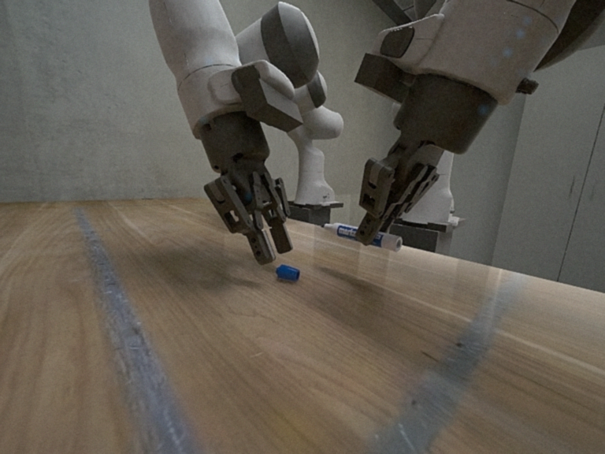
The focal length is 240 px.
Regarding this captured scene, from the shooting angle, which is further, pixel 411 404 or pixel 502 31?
pixel 502 31

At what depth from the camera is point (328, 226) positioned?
13.43 inches

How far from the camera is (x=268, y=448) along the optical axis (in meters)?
0.117

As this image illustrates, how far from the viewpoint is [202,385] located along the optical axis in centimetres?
14.9

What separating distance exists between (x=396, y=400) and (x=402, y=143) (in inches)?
7.83

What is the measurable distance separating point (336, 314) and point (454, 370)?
9.9 cm

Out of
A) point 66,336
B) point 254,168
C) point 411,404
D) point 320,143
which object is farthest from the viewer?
point 320,143

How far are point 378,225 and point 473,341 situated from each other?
133mm

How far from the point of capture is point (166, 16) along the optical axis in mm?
258

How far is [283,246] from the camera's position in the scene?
0.326 metres

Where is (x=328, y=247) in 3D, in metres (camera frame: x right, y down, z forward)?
(0.050, 0.039, 0.459)

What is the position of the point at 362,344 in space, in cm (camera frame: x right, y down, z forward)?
(4.8, 9.3, 19.4)

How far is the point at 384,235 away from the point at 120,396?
259 mm

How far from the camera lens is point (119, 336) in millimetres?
190

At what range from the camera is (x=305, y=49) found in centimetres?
31.9

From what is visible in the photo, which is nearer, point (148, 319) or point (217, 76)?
point (148, 319)

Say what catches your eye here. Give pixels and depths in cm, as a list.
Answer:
- blue pen cap (289, 275): 29.7 cm

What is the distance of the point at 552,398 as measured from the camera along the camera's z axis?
0.497ft
